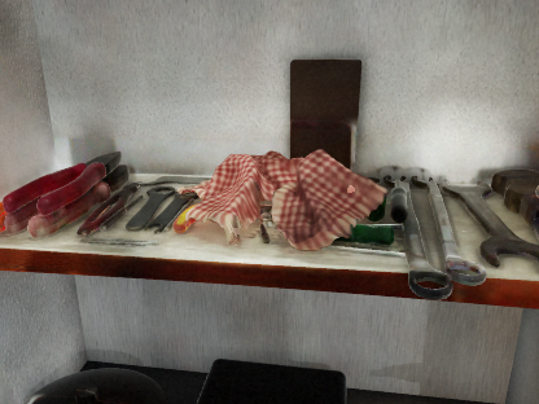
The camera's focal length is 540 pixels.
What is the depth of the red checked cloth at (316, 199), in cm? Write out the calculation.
Actual span ≈ 19.2 cm
Edge pixels: (199, 203), (384, 198)
Apparent span = sqrt((384 - 199)^2 + (203 - 198)^2) = 185 px
Distance from the camera = focal length * actual span / apparent span = 540 * 19.2 / 185 = 56.0 cm
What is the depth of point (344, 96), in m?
0.68
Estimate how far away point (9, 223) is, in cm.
57.9
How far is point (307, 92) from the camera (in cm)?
68.3
